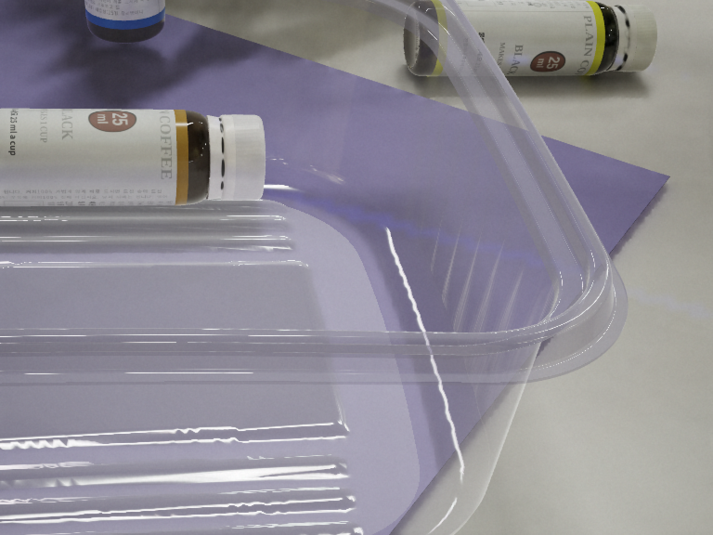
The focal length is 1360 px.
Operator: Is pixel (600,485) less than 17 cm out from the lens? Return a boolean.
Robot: false
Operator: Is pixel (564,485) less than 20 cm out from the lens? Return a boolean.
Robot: false
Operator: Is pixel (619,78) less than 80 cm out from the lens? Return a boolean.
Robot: true
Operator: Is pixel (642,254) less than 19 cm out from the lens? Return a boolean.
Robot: false
